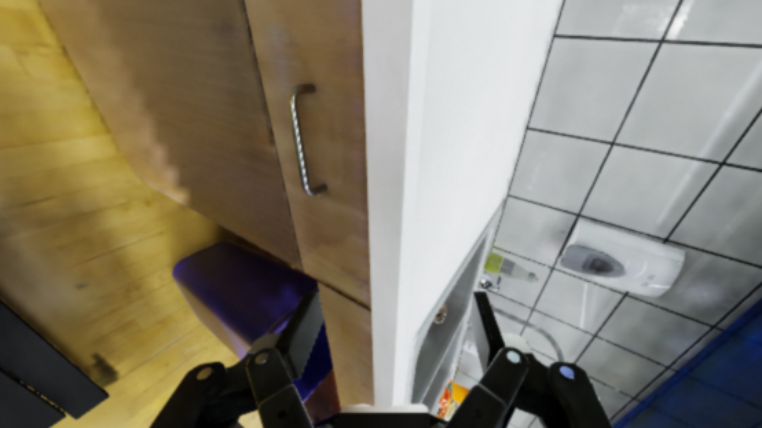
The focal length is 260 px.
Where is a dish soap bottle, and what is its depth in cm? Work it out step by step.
Location: (510, 267)
Opposite edges: (487, 259), (526, 279)
Size in pixels = sqrt((526 - 487)^2 + (279 - 259)^2) = 44 px
Physical size: about 13.2 cm
Depth = focal length * physical size / size in pixels = 260 * 13.2 / 44 = 78.0 cm
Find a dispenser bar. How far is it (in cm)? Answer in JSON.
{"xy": [586, 260], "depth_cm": 67.9}
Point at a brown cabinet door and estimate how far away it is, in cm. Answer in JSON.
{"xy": [132, 11], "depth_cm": 33.4}
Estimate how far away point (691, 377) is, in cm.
74.3
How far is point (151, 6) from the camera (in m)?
0.310
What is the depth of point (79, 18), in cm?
41.4
